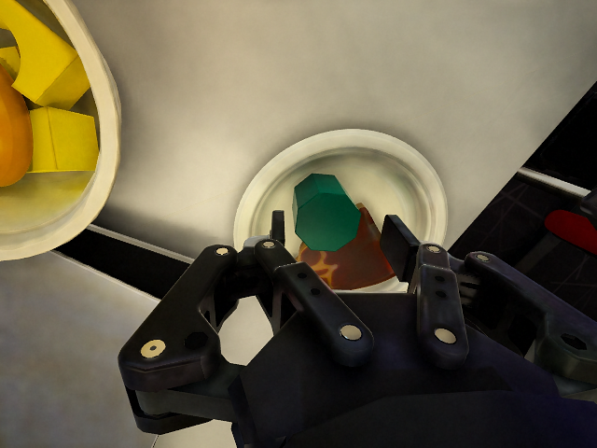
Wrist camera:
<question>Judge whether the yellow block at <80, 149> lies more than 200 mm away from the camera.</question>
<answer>No</answer>
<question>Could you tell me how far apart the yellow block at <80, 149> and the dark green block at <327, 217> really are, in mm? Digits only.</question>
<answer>138</answer>
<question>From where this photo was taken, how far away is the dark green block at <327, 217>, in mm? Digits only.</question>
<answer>169</answer>
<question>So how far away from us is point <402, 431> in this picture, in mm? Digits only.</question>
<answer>39</answer>
